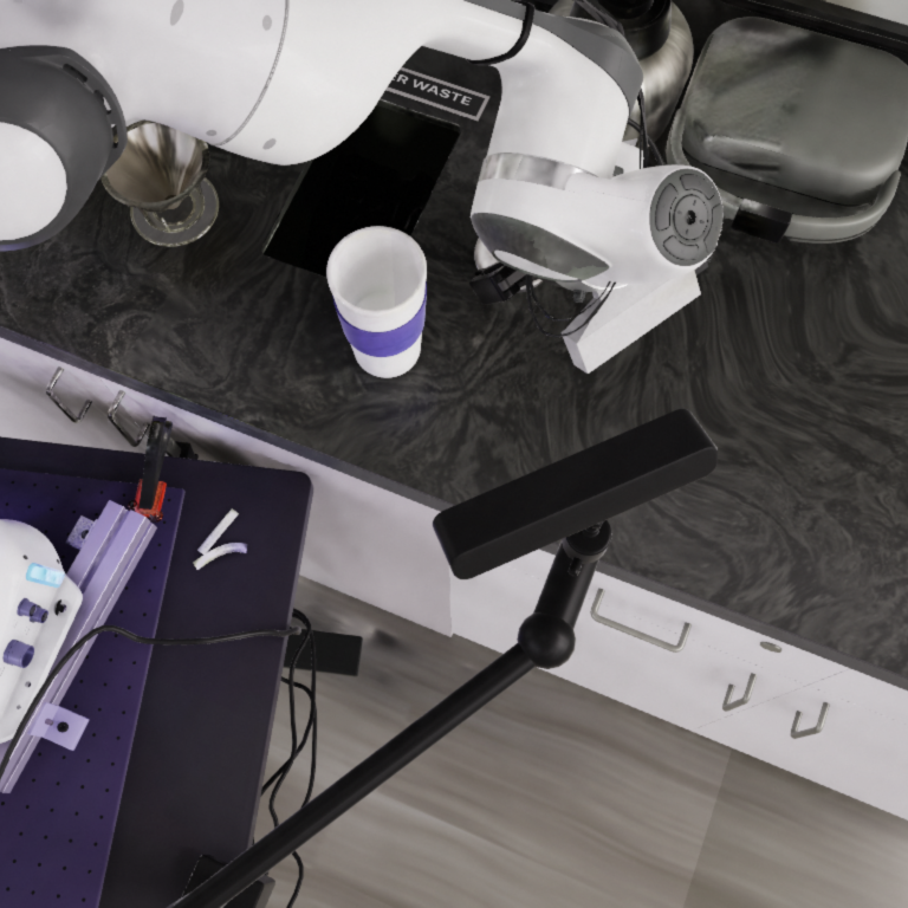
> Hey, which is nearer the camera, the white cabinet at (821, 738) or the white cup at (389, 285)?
the white cup
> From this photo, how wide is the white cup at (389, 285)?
8.4 cm
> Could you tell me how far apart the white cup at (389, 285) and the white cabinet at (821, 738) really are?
83.5 cm
